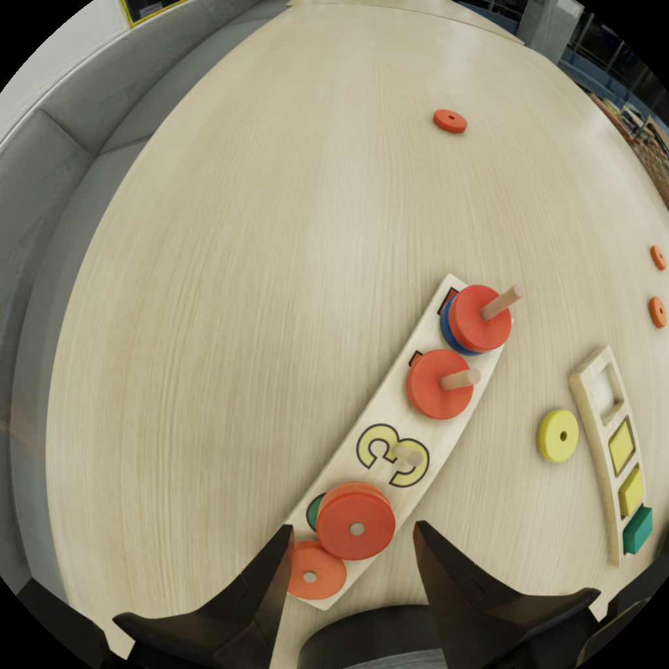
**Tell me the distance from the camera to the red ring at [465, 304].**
Around 13.7 cm

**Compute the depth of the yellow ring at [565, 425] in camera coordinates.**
Around 14.0 cm

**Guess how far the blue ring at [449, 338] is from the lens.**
Around 14.5 cm

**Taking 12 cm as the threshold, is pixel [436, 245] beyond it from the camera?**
Yes

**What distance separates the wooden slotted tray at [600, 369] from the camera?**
Around 14.7 cm

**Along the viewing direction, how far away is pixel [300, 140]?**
Around 21.5 cm

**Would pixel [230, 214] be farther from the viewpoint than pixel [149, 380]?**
Yes

